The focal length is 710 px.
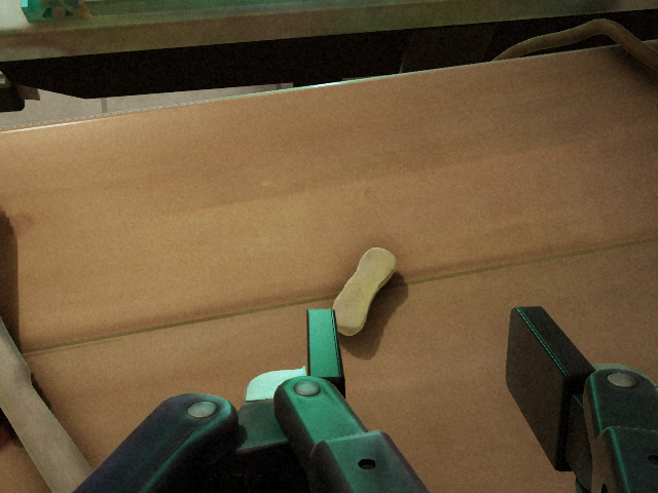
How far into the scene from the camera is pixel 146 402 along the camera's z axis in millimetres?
219

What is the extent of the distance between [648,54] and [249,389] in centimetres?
21.3

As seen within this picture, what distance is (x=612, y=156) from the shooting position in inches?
10.25

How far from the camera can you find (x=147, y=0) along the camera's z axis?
1.387 feet

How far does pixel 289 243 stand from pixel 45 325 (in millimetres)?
82

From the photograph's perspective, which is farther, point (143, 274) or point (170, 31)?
point (170, 31)

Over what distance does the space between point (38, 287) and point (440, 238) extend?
134 mm

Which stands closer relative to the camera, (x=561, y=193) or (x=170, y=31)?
(x=561, y=193)

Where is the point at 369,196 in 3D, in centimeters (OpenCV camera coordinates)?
(1.4, -1.7, 24.9)

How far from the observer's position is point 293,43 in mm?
481

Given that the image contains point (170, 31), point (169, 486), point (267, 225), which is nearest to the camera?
point (169, 486)

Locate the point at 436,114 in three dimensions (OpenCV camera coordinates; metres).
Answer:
(0.040, -0.049, 0.263)

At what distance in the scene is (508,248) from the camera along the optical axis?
24.5 centimetres

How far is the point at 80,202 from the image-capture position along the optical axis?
0.242 meters

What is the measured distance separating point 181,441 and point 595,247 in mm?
181

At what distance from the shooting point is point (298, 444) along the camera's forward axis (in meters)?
0.111

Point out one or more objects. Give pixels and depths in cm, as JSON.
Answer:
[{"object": "power cord", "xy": [636, 44], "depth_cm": 26.9}]

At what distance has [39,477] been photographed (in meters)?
0.209
